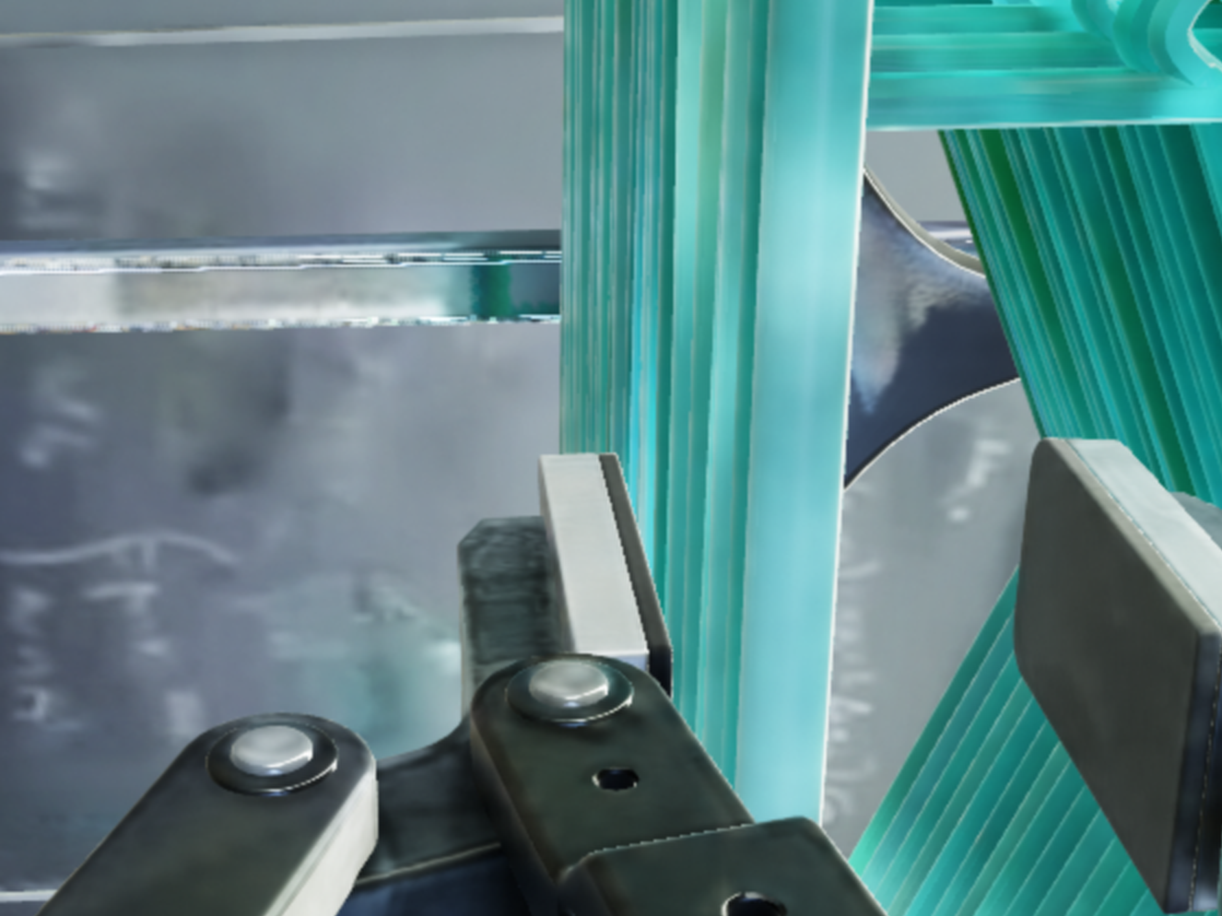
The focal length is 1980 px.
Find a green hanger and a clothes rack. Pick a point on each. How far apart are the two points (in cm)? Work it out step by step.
Green hanger: pixel (823, 9), depth ≈ 17.6 cm
Clothes rack: pixel (169, 269), depth ≈ 62.5 cm
Difference across the image ≈ 11.7 cm
Depth difference = 62.5 - 17.6 = 44.9 cm
Distance = √(difference across the image² + depth difference²) = √(11.7² + 44.9²) = 46.4 cm
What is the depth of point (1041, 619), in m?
0.162
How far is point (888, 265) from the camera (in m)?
0.549
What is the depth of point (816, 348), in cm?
18.8
